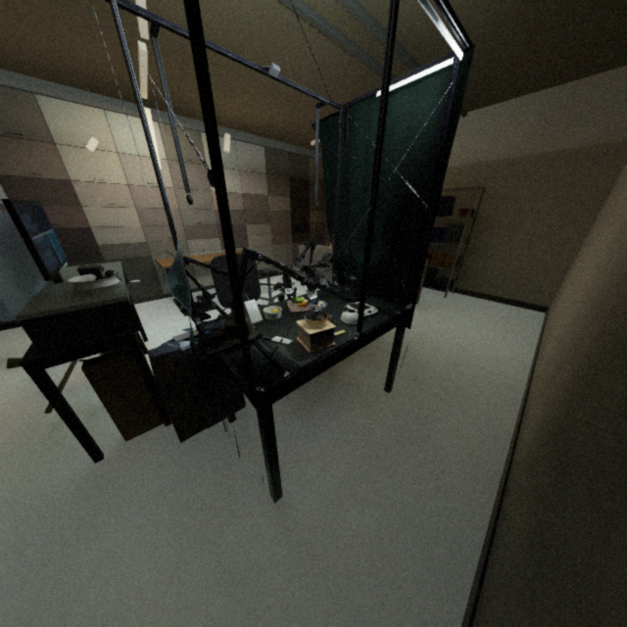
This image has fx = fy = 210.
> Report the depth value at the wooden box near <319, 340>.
around 994 mm
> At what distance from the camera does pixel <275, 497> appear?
around 1055 mm
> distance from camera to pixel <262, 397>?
around 749 mm
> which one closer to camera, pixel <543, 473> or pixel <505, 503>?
pixel <543, 473>
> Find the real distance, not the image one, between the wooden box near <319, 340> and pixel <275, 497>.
around 845 mm
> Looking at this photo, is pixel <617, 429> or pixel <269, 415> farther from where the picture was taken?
pixel <269, 415>
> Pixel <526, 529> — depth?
around 649 mm
